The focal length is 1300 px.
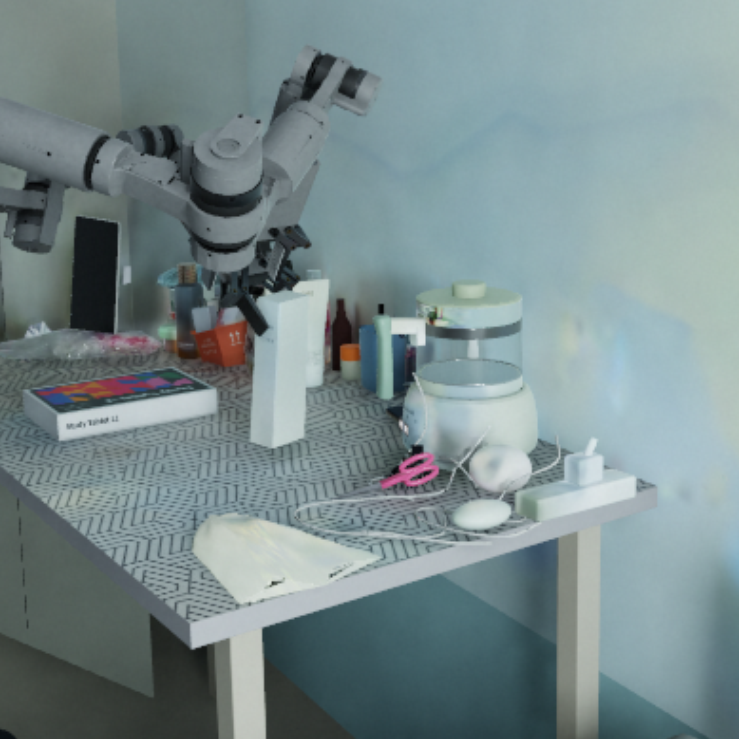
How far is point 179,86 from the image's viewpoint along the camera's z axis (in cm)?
245.0

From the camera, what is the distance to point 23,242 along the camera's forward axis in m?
1.99

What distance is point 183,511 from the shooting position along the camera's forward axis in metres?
1.61

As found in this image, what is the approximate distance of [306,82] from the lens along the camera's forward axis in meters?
1.40

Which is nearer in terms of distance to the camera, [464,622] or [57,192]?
[57,192]

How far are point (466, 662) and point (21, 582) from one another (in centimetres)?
119.4

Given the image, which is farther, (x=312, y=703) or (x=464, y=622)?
(x=312, y=703)

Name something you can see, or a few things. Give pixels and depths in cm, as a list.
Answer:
- colourful box (124, 407): 194.7 cm
- tall white carton (280, 354): 176.5 cm
- black rectangular panel (101, 287): 245.2 cm
- white packaging (238, 561): 143.1 cm
- glass kettle (491, 342): 170.3 cm

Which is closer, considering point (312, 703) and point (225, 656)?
point (225, 656)

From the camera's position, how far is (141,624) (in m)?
2.66

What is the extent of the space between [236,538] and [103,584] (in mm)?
1322

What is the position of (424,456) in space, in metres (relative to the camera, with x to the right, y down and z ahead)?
(0.070, 0.111, 1.680)

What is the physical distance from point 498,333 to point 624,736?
0.58m

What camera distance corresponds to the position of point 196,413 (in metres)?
2.01

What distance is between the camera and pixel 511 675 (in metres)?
2.03

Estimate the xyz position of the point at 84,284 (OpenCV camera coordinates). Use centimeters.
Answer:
(-55.5, -16.6, 250.6)

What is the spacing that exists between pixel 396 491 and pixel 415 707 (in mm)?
769

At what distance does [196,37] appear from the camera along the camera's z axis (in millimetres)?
2450
